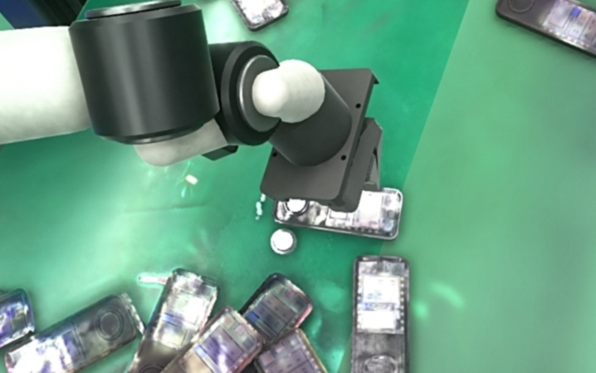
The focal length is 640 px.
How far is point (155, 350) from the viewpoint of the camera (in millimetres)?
536

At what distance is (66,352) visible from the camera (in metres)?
0.54

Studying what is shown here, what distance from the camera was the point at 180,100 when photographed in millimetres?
294

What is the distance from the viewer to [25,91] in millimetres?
298

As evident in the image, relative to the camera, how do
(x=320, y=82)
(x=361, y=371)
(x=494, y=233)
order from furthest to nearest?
(x=494, y=233) → (x=361, y=371) → (x=320, y=82)

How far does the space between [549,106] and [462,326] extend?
219 mm

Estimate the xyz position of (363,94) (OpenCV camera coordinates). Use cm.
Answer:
(4.5, -6.4, 44.3)

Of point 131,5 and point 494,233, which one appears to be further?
point 494,233

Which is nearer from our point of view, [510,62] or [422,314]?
[422,314]

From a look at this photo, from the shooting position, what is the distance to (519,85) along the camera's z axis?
59.3 cm

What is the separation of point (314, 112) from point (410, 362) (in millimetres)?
239

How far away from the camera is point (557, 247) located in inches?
21.16

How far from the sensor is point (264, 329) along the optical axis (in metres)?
0.53

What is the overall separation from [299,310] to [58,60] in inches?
12.15

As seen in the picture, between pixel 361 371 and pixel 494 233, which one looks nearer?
pixel 361 371

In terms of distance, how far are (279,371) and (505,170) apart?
264 mm

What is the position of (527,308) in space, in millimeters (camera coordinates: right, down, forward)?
(188, 100, 523)

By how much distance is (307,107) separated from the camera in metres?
0.38

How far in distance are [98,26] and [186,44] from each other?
0.128ft

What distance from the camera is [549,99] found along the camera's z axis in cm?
58.5

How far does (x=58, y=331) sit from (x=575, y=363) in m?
0.43

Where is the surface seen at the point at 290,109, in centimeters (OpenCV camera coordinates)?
(-0.4, -4.3, 35.6)

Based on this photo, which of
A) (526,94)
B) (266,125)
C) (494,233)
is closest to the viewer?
(266,125)
